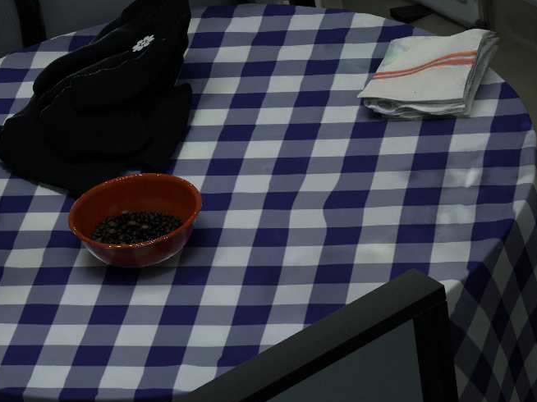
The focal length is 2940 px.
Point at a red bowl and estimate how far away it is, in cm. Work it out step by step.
Position in the image: (92, 210)
Endpoints: (68, 220), (195, 220)
Size in the image = 195 − 68 = 127 px
Physical size ≈ 15.9 cm
Depth = focal length × physical size ÷ size in the image = 2940 × 15.9 ÷ 127 = 368.1 cm
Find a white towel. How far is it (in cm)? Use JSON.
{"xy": [437, 76], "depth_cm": 376.9}
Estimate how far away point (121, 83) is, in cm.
379.2
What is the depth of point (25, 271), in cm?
359.4
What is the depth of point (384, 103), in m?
3.773
